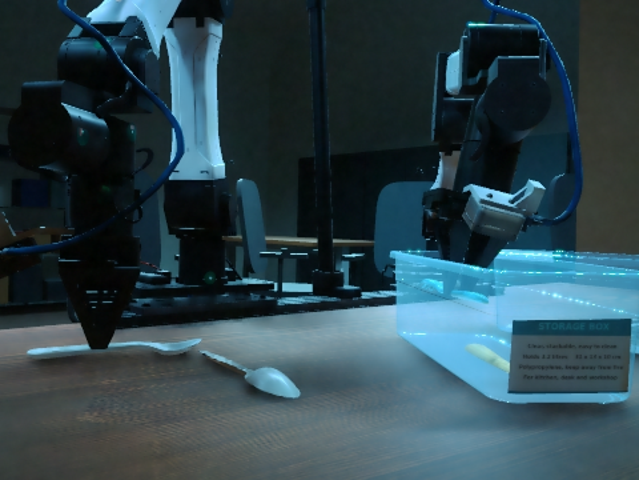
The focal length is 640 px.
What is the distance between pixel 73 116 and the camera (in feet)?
1.605

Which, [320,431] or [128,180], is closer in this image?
[320,431]

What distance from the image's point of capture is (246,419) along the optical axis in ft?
1.388

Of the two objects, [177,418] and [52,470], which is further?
[177,418]

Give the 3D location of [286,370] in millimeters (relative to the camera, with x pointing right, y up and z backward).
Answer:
(-29, -116, -568)

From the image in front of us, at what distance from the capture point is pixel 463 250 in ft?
2.084

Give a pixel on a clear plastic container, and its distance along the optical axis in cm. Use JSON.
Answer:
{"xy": [586, 320], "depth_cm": 47.5}

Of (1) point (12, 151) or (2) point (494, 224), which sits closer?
(1) point (12, 151)

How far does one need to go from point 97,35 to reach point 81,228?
166 mm

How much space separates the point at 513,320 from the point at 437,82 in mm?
498

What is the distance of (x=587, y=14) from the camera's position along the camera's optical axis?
1.482 m

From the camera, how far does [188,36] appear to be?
30.17 inches

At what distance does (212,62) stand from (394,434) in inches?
21.58

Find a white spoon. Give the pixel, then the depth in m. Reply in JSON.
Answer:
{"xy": [60, 351], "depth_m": 0.573}

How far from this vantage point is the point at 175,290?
78.9cm

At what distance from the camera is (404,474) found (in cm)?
34.1

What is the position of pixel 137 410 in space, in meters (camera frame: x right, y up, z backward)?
(-0.125, -0.117, -0.435)

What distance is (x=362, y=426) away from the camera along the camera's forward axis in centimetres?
41.8

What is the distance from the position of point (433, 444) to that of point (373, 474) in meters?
0.063
